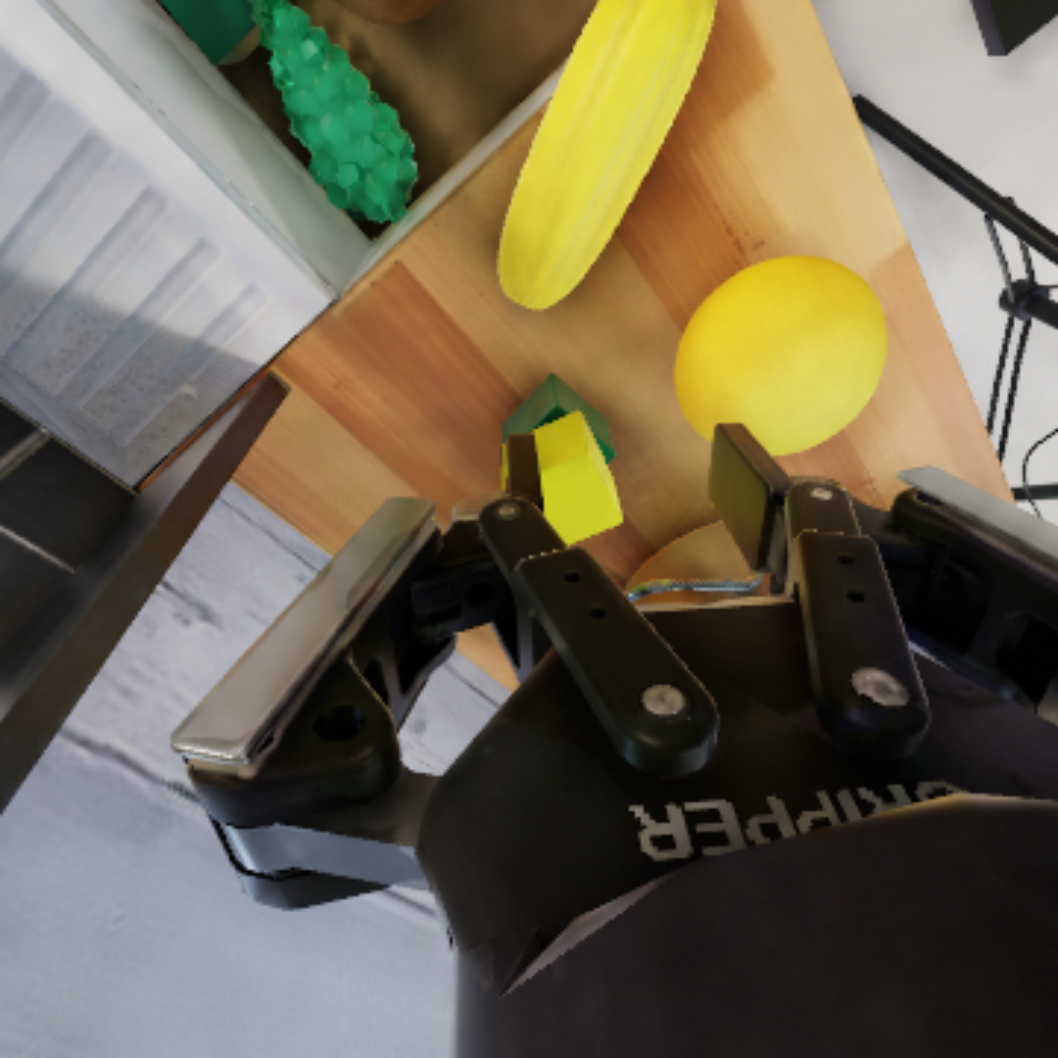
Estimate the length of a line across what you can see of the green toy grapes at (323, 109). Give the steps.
Physical size ≈ 3.4 cm
Edges: (291, 126), (369, 87)
Size in the image = √((369 − 291)² + (126 − 87)²) = 87 px
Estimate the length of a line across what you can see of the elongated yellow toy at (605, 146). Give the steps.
Physical size ≈ 3.1 cm
Edges: (543, 118), (649, 166)
Size in the image = √((649 − 543)² + (166 − 118)²) = 116 px
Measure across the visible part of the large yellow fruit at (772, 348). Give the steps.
Physical size ≈ 5.8 cm
Edges: (715, 291), (847, 423)
Size in the image = √((847 − 715)² + (423 − 291)²) = 187 px
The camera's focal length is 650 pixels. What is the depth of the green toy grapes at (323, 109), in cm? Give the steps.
Distance from the camera = focal length × physical size / size in the image = 650 × 3.4 / 87 = 25.4 cm
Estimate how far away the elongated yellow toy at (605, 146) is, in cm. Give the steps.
Distance from the camera = focal length × physical size / size in the image = 650 × 3.1 / 116 = 17.4 cm
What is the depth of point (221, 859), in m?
0.18
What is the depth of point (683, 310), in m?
0.23
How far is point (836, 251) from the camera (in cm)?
21.8
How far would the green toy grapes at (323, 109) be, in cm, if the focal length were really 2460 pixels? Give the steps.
Distance from the camera = focal length × physical size / size in the image = 2460 × 3.4 / 87 = 96.1 cm
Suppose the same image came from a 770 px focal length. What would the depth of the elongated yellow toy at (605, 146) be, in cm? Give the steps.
Distance from the camera = focal length × physical size / size in the image = 770 × 3.1 / 116 = 20.6 cm
